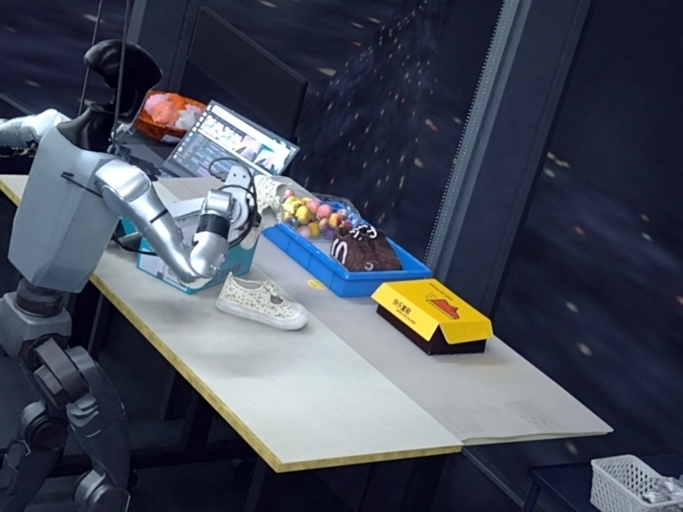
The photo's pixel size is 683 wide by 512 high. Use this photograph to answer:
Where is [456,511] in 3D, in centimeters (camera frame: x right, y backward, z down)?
(27.6, -406.5, 61.4)

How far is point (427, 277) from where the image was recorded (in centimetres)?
416.7

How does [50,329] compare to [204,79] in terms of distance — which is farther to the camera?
[204,79]

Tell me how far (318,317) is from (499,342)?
41.1cm

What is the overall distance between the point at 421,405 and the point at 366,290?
47.0cm

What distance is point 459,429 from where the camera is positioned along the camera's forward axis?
3187 millimetres

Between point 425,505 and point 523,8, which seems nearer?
point 425,505

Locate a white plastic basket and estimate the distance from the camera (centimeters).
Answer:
(618, 496), 328.9 centimeters

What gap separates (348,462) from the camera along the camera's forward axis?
117.33 inches

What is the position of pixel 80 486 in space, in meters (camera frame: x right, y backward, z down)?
(-0.524, -3.403, 0.463)

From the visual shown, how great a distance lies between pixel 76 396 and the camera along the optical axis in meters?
3.24

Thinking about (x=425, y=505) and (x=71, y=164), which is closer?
(x=71, y=164)

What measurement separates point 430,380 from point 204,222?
1.883ft

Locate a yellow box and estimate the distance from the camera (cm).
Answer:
(433, 325), 343.3 cm

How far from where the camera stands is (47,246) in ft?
10.30

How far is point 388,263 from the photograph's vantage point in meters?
3.71

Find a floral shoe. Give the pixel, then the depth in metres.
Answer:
(282, 312), 3.384 metres

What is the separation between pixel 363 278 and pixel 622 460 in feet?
2.19

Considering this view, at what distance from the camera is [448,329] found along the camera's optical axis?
3.44 m

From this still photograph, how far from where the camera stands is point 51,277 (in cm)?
317.5
